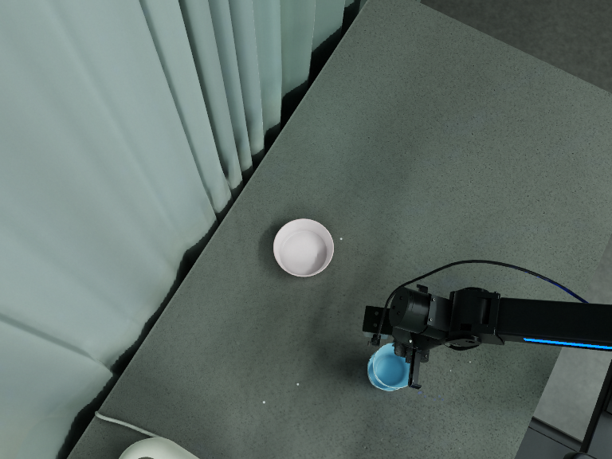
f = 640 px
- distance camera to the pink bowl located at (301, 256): 1.33 m
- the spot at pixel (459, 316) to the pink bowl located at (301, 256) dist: 0.50 m
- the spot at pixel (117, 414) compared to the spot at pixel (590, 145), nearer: the spot at pixel (117, 414)
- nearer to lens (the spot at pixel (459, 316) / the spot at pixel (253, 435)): the spot at pixel (459, 316)
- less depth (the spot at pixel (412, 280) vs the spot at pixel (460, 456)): the spot at pixel (412, 280)
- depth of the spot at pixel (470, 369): 1.26 m
